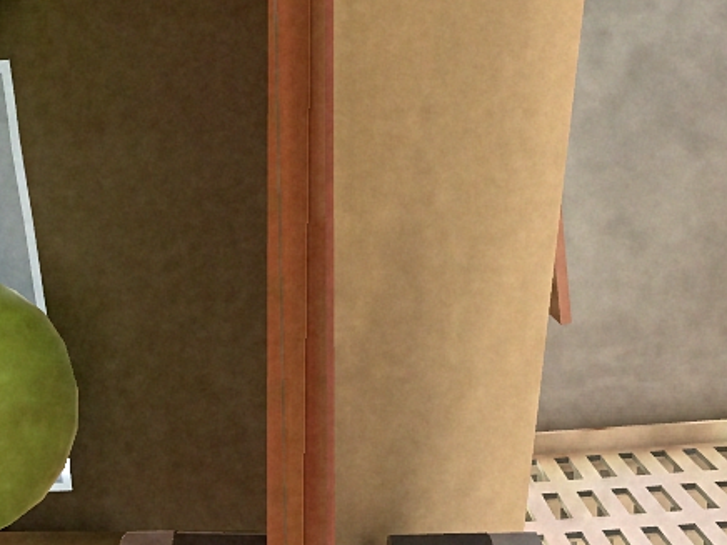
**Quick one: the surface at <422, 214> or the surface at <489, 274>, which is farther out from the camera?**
The surface at <489, 274>.

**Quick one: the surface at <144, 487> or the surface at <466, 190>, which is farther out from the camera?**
The surface at <144, 487>.

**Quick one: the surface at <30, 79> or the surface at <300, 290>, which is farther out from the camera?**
The surface at <30, 79>.

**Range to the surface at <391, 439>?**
~0.103 metres.

